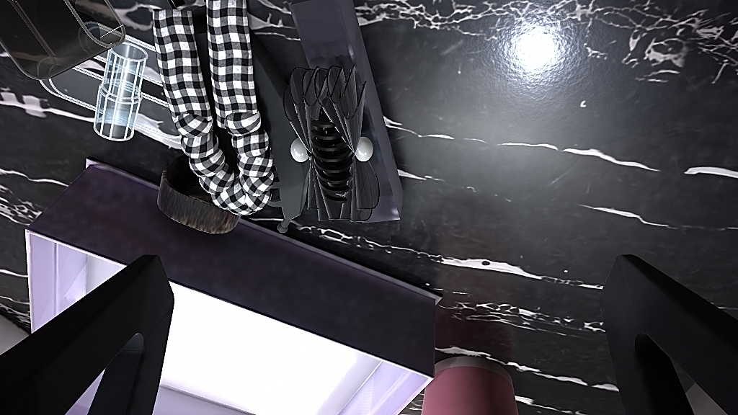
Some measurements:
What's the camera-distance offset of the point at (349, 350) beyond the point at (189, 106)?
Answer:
6.1 in
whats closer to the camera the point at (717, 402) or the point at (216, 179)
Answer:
The point at (717, 402)
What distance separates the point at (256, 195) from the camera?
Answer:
9.4 in
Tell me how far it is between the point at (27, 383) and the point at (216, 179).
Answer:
6.9 in
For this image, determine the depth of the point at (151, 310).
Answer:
3.8 in
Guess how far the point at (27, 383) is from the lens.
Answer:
2.5 in
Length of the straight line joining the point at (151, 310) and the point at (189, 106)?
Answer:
5.5 in
